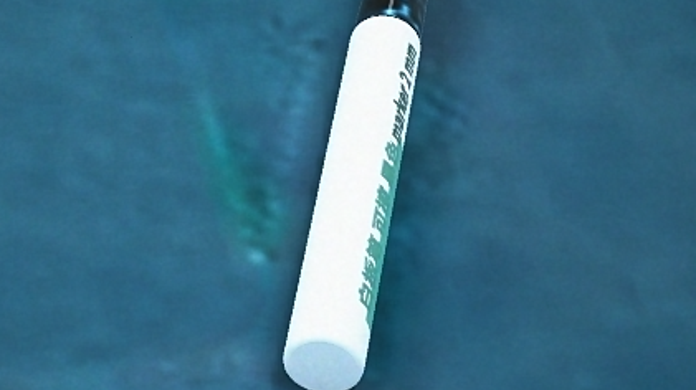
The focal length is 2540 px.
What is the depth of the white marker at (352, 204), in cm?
50.8
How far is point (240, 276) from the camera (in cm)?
50.7
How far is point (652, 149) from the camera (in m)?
0.54
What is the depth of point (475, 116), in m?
0.55
